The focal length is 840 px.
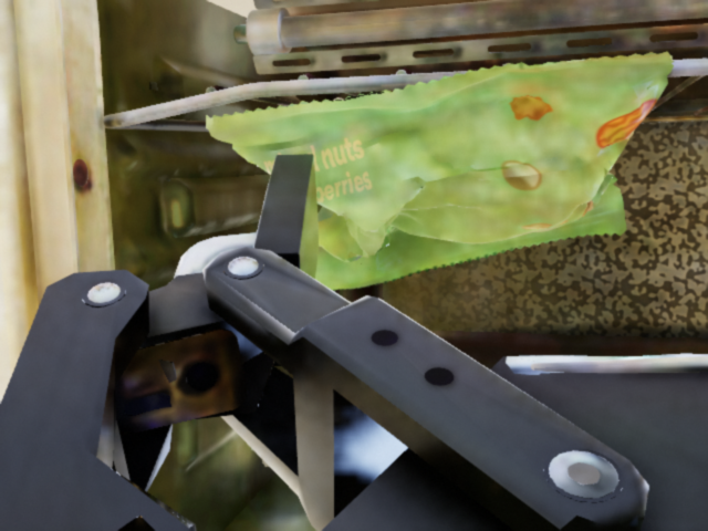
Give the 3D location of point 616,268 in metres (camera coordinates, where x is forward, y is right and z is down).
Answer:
(0.369, 0.115, 0.001)

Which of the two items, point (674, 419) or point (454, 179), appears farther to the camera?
point (454, 179)

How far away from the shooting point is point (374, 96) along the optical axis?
0.154 metres

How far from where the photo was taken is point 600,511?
0.073m

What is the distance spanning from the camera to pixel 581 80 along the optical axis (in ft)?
0.493

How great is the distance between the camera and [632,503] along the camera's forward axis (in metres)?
0.074

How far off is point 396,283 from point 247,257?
0.276 metres

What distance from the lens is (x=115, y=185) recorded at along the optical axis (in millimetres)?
200

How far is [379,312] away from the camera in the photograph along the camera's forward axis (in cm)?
10.0

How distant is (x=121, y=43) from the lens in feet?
0.666

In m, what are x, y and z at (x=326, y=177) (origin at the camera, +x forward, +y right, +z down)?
(0.172, -0.006, -0.018)

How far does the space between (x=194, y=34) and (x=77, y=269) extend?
0.091m

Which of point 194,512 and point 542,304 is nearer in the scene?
point 194,512

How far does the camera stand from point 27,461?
3.36 inches

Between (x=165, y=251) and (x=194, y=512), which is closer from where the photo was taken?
(x=165, y=251)

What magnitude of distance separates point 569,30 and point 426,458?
10.53 inches
